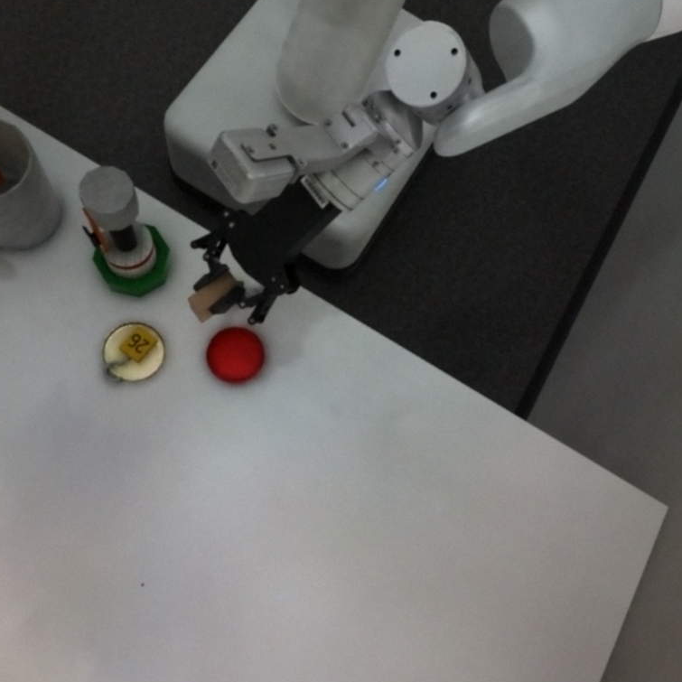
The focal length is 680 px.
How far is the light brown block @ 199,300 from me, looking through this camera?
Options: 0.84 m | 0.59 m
0.59 m

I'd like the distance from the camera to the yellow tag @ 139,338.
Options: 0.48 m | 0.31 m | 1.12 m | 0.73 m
0.73 m

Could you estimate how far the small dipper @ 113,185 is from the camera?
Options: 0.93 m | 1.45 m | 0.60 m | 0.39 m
0.60 m

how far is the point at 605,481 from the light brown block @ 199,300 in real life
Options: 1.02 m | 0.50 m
0.50 m

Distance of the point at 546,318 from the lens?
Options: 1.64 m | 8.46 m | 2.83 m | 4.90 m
1.64 m

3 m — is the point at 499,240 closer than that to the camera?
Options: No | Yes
Yes

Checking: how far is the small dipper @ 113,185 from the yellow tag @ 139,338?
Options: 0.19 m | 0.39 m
0.19 m

